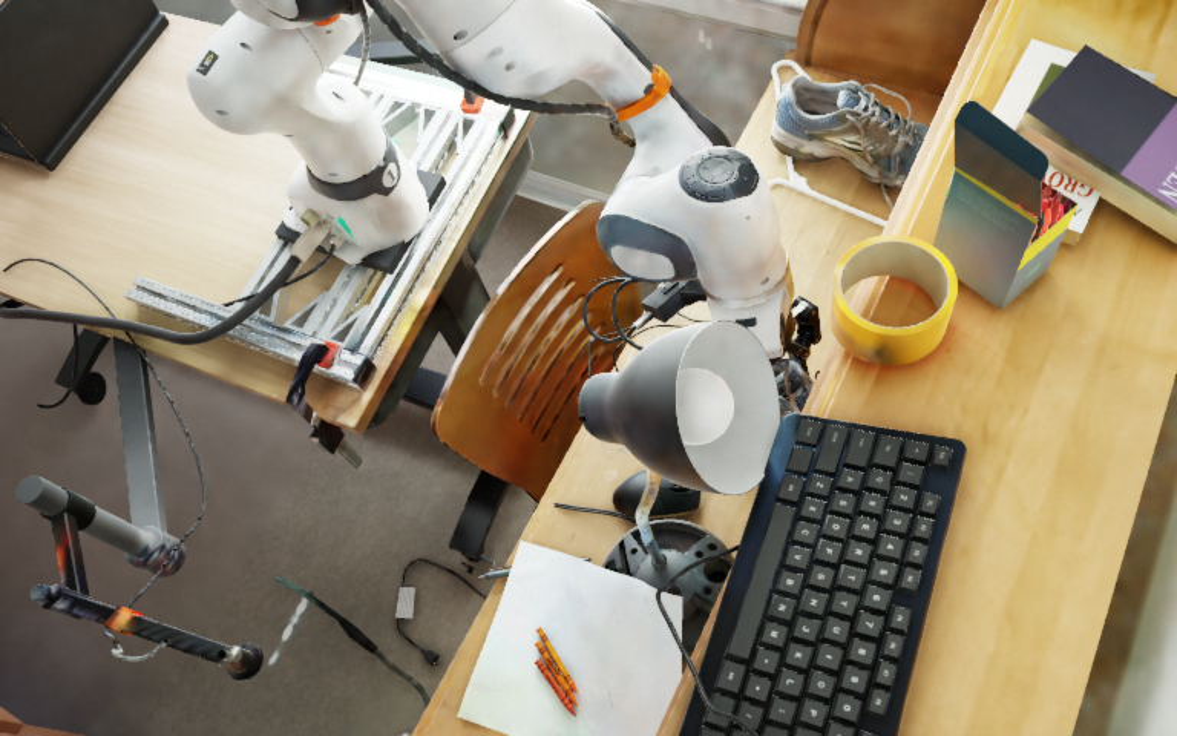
How do the yellow tape roll seen at (857,259) and the crayon box compare, which is closer to the camera? In this photo, of the yellow tape roll seen at (857,259) and the crayon box, the one closer to the camera is the crayon box.
How much distance separates the camera from the dark grey desk lamp seen at (699,407)? In this image, the depth of the dark grey desk lamp seen at (699,407) is roughly 67.3 cm.
Jaw opening for the yellow tape roll seen at (857,259)? The width across the yellow tape roll seen at (857,259) works out to 8.9 cm.
What is the depth value of the grey blue shoe seen at (889,160)? The depth at the grey blue shoe seen at (889,160) is 127.1 cm.
